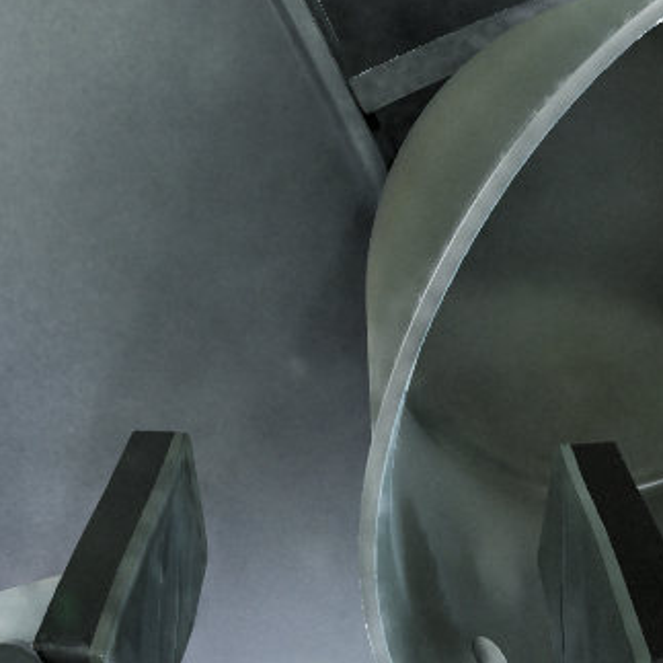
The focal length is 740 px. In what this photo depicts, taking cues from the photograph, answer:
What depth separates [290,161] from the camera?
0.181 metres

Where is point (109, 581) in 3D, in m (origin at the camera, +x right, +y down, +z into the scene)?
(-0.021, 0.023, 0.063)

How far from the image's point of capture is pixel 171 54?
0.169m

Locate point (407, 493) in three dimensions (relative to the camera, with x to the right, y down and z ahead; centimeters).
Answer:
(1.5, 3.3, 14.6)

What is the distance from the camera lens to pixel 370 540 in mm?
83

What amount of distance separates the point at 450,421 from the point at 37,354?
0.386ft

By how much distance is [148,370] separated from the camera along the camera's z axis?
0.660ft

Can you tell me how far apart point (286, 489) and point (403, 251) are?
12.8cm

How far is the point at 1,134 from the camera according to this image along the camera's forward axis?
0.174 meters

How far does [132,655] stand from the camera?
63mm

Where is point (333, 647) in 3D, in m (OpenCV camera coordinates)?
(0.000, 0.112, 0.245)

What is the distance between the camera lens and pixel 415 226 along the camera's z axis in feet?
0.342

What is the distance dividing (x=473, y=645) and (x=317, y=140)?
12.2 centimetres

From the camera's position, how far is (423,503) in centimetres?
15.7

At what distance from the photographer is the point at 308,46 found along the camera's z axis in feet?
0.550
